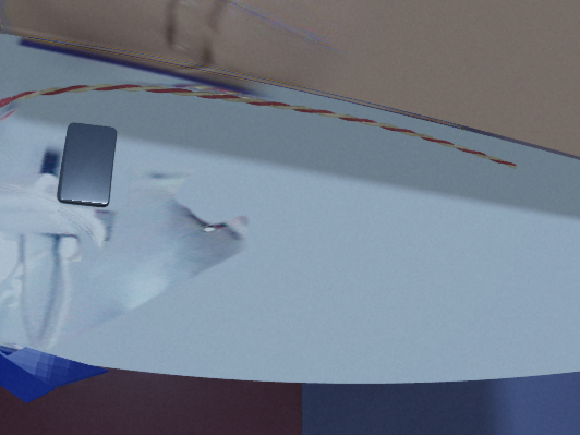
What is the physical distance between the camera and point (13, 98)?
55.7cm

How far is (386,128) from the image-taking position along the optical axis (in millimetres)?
742

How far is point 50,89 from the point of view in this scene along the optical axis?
57.7 centimetres

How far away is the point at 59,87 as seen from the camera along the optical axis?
58.4cm

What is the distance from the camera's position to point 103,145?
0.582 m

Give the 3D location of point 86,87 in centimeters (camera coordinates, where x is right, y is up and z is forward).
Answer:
(-24.6, 15.2, 59.6)

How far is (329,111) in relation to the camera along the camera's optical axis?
713mm

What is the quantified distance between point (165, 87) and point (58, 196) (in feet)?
0.638

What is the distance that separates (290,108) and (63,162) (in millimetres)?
300

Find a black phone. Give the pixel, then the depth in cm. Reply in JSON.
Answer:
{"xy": [93, 166], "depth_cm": 56.9}

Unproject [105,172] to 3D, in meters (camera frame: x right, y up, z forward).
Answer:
(-0.207, 0.047, 0.572)

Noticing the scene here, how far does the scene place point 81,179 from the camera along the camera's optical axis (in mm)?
559

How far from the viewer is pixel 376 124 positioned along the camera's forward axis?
0.734 metres
